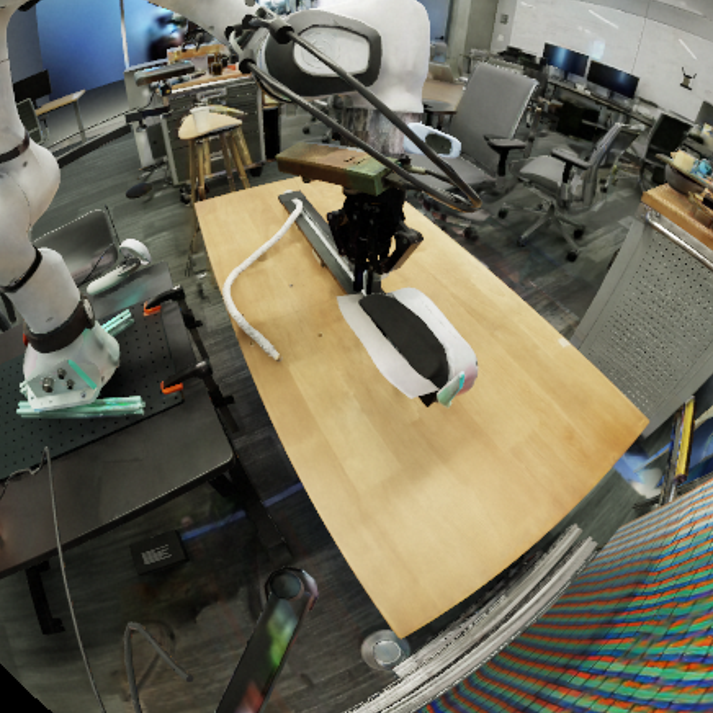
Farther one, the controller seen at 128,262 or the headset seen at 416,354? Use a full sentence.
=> When the controller seen at 128,262 and the headset seen at 416,354 are compared by camera distance, the farther is the controller.
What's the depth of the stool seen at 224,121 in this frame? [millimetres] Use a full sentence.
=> As far as I can tell, the stool seen at 224,121 is 1594 mm from the camera.
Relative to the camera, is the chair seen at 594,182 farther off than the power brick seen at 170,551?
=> yes
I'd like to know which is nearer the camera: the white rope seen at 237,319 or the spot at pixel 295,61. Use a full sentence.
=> Between the white rope seen at 237,319 and the spot at pixel 295,61, the one that comes first in depth is the spot at pixel 295,61.
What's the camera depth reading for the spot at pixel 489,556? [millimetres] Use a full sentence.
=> Relative to the camera, the spot at pixel 489,556 sits at a depth of 467 mm.
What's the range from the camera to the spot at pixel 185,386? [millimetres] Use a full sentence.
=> The spot at pixel 185,386 lies at roughly 641 mm from the camera.
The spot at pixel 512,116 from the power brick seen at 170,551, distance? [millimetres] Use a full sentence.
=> In the real scene, the spot at pixel 512,116 and the power brick seen at 170,551 are separated by 2376 mm, point to point.
